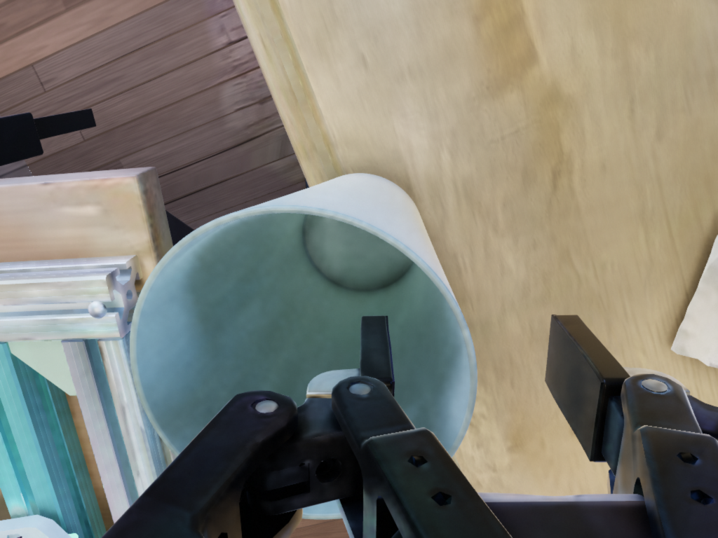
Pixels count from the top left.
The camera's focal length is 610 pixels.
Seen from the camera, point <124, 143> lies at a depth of 1.227 meters.
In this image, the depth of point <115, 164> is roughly 1.246 meters.
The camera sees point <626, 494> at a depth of 0.097 meters.
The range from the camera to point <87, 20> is 1.153 meters.
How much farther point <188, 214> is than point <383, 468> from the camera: 1.170 meters.
